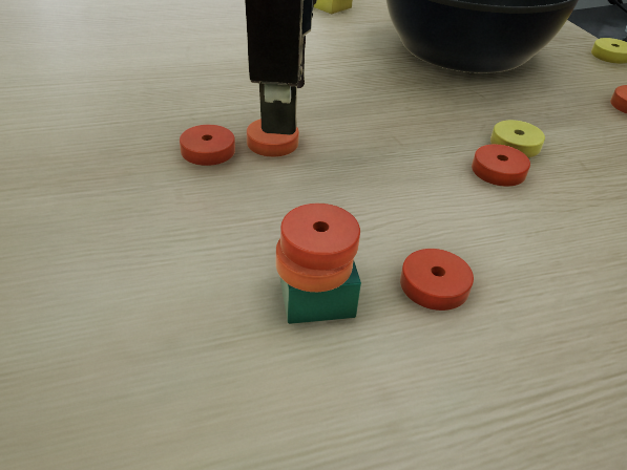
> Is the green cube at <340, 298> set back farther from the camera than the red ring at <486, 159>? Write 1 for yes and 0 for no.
0
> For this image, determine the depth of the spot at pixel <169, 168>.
36.9 cm
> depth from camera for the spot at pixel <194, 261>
30.4 cm
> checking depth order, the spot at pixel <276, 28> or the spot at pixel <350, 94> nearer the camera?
the spot at pixel <276, 28>
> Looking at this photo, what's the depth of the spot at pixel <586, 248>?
32.9 cm
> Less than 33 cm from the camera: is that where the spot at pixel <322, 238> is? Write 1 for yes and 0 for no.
1
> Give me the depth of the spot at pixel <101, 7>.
57.8 cm
